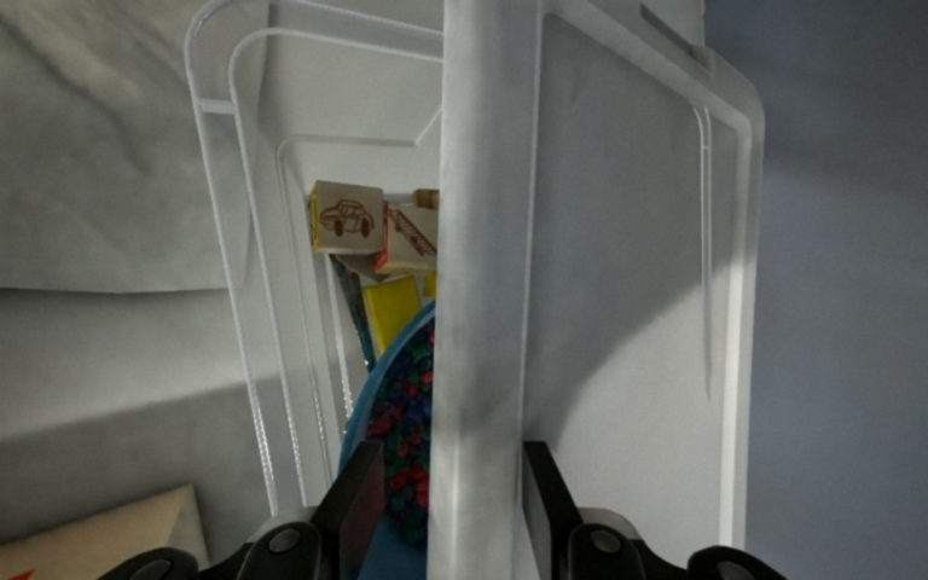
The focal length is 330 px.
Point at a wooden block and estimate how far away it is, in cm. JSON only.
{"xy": [335, 219], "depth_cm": 14.9}
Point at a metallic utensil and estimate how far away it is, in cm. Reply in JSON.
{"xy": [360, 326], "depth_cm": 18.6}
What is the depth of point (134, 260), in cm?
14.2
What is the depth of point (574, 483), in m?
0.122
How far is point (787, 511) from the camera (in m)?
0.374
